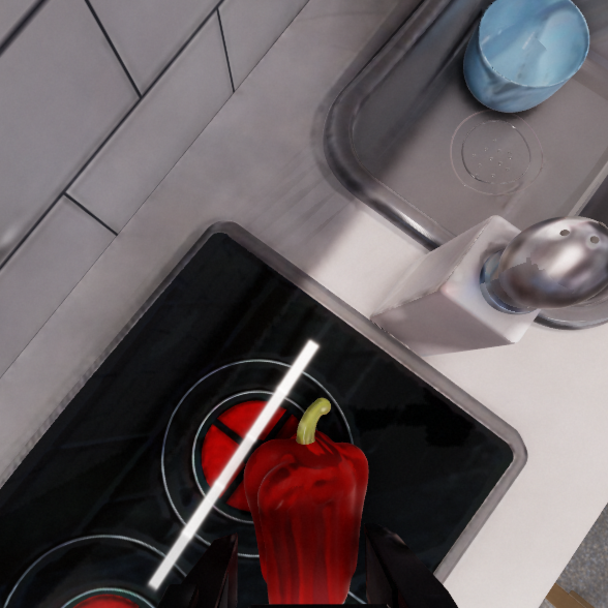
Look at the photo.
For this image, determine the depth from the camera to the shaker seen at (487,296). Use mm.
about 92 mm

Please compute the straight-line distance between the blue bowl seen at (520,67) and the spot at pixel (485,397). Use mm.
about 274 mm

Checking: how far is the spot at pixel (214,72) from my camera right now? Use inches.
about 6.2 in

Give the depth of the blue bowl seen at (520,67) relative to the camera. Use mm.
about 268 mm

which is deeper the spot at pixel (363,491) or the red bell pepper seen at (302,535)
the spot at pixel (363,491)

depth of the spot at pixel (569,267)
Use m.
about 0.073 m

